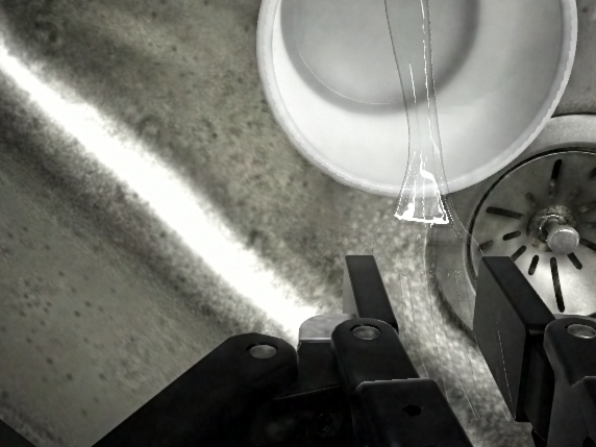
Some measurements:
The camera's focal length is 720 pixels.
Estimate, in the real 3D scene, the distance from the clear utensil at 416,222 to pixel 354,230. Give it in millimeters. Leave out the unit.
125
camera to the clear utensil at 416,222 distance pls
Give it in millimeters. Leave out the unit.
174
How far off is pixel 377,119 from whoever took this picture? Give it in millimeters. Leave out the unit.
262
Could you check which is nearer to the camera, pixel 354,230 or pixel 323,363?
pixel 323,363
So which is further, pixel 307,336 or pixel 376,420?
pixel 307,336
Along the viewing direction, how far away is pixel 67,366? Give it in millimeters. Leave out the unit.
212
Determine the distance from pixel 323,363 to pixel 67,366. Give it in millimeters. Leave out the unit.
113
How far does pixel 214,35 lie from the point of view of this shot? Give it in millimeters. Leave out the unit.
267
